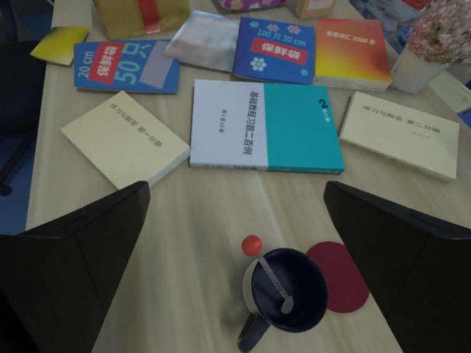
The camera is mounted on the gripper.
The gripper's remaining advance to be level with the surface at (260, 163) is 10 inches.
Counting only the direction the gripper points, the stirrer is ahead of the jaw tips by 3 inches.
Measured sideways from the fingers, the position of the stirrer is 1 inch right.
Compared with the fingertips, the surface at (260, 163) sits off to the side by 2 inches right.
